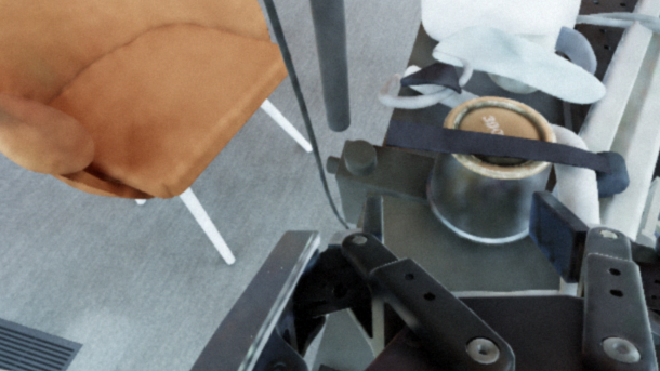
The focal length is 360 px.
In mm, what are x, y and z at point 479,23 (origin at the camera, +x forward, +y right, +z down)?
(277, 127, -135)

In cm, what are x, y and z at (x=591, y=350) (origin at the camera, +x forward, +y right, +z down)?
(6.3, 5.0, 3.1)

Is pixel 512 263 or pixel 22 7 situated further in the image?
pixel 22 7

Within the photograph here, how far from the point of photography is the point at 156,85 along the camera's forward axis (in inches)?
38.98

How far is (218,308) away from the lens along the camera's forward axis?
1.114 meters

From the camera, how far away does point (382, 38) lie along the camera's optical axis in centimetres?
168.9

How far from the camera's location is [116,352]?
1102 millimetres

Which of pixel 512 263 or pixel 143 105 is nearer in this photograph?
pixel 512 263

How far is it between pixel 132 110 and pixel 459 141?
0.948 meters

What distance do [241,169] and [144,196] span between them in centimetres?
50.3

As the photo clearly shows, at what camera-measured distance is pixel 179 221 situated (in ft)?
4.268

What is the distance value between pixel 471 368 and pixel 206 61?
3.543 feet

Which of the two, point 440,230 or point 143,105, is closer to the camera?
point 440,230

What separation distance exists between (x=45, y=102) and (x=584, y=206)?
119.6 centimetres

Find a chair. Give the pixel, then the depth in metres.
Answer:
(77,50), 1.061 metres

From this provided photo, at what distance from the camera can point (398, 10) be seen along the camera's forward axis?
1800mm

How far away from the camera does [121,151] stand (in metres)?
0.876

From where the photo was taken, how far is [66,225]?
1.366 metres
